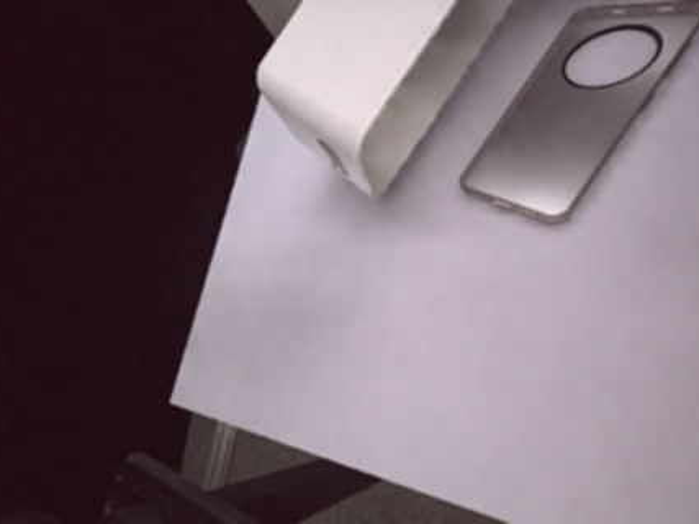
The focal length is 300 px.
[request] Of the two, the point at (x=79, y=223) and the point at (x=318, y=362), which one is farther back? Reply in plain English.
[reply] When the point at (x=79, y=223) and the point at (x=318, y=362) are compared by camera distance, the farther is the point at (x=79, y=223).
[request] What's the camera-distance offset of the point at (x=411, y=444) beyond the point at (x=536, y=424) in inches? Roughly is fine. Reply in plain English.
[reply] The distance from the camera to the point at (x=411, y=444) minus the distance to the point at (x=536, y=424) comes out to 1 inch.
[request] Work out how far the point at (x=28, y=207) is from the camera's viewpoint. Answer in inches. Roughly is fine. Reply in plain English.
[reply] Relative to the camera, the point at (x=28, y=207) sits at a depth of 33 inches.
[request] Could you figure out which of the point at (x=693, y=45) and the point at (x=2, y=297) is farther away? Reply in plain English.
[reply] Between the point at (x=693, y=45) and the point at (x=2, y=297), the object deeper in the scene is the point at (x=2, y=297).
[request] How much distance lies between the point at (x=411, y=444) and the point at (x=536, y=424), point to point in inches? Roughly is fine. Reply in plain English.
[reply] The point at (x=536, y=424) lies at a distance from the point at (x=411, y=444) of about 3 inches.
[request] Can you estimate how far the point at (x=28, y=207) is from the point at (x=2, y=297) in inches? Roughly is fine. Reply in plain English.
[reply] A straight line from the point at (x=2, y=297) to the point at (x=28, y=207) would be 10 inches long.
